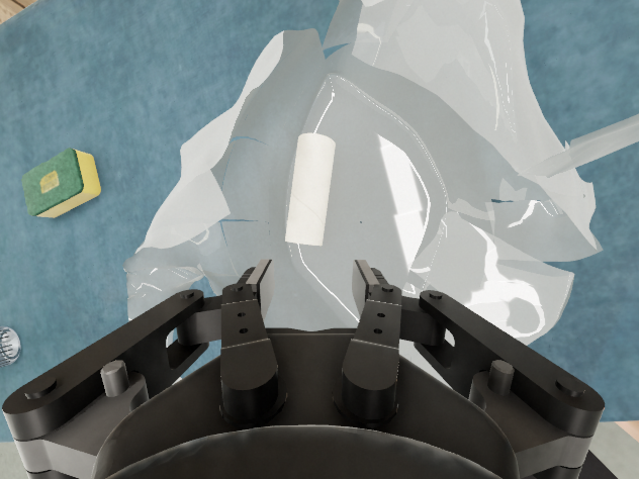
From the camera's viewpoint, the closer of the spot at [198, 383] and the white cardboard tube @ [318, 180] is the spot at [198, 383].
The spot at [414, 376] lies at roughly 6.7cm from the camera.
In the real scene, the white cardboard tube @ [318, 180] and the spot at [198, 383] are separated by 21.7cm, point to point.
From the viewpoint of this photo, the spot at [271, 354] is 6.2cm away.
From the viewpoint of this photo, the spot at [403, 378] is 6.6cm away.
